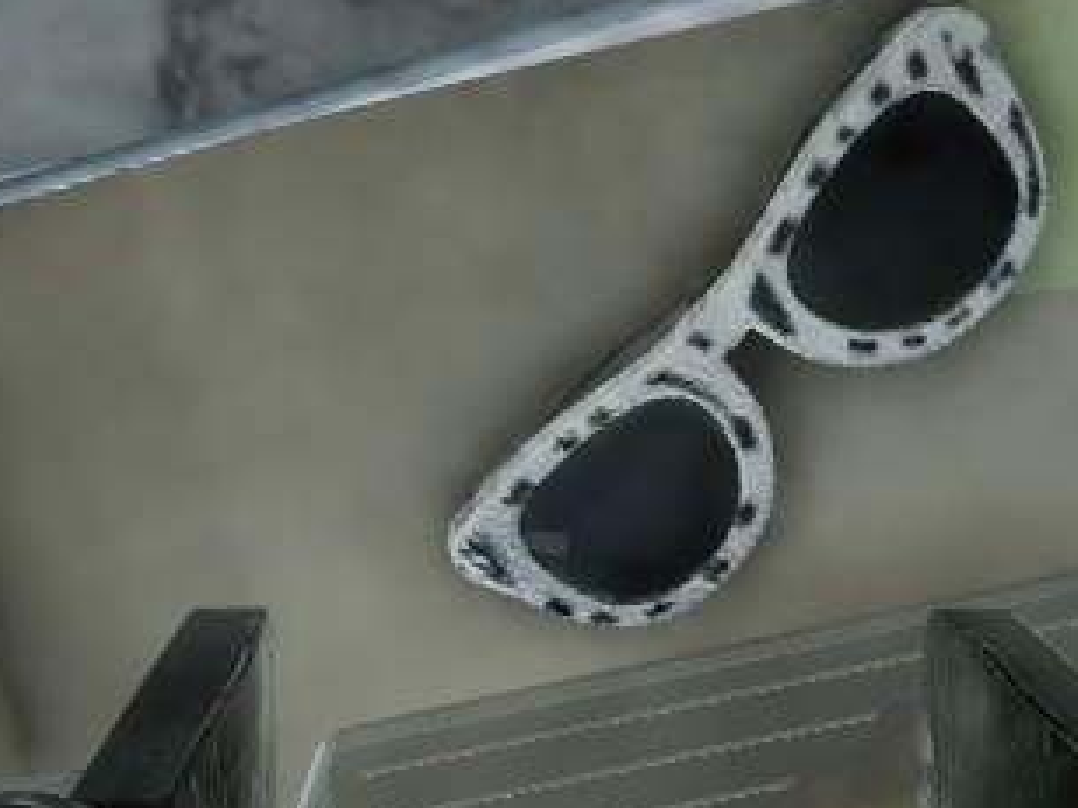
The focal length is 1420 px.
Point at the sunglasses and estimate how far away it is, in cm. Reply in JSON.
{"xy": [890, 145], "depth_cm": 21.9}
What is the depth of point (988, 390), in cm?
24.7
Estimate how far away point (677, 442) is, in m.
0.231
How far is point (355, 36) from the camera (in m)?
0.237
